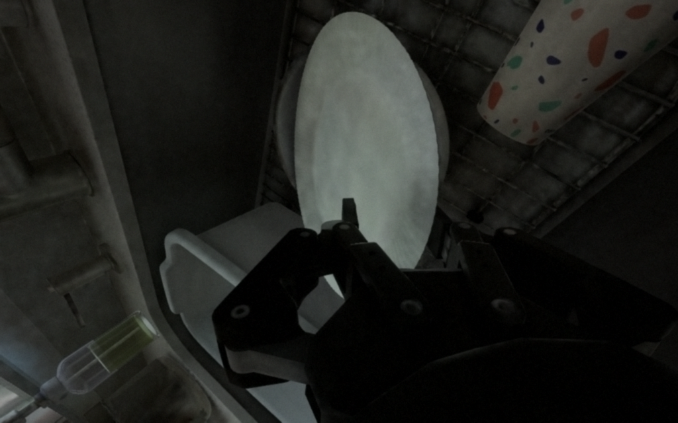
**The wire sink grid at (638,133) or the clear soap dispenser at (79,368): which one is nearer the camera? Tell me briefly.**
Looks like the wire sink grid.

**By how much does the camera's distance to the soap dispenser cap at (53,388) exceed its distance to the spot at pixel (579,149)? Tell me briefly.**
5.5 inches behind.

**The clear soap dispenser at (79,368) and the wire sink grid at (638,133): distance? Tell me briefly.**
Roughly 28.6 inches.

**What is the depth separation between the spot at pixel (404,303) and the faucet at (19,195), the farther of the two? Tell me briefly.**
The faucet at (19,195) is 7.0 inches farther back.

**How far into the scene is the spot at pixel (579,215), counting from the camera? Tell me briefly.**
I'd say 9.9 inches.

